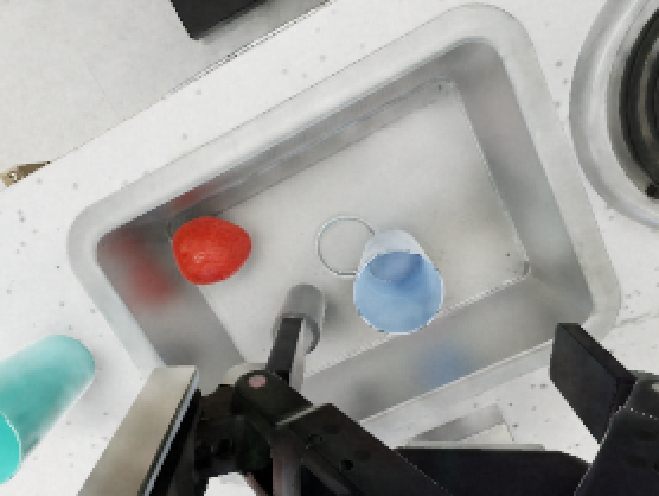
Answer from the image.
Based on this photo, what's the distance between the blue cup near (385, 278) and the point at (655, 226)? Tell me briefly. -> Roughly 154 mm.
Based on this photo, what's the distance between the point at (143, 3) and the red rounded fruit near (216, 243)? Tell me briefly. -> Roughly 632 mm.
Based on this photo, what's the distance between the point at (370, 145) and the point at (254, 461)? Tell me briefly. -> Roughly 212 mm.
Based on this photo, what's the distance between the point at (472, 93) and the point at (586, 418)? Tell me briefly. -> Roughly 184 mm.
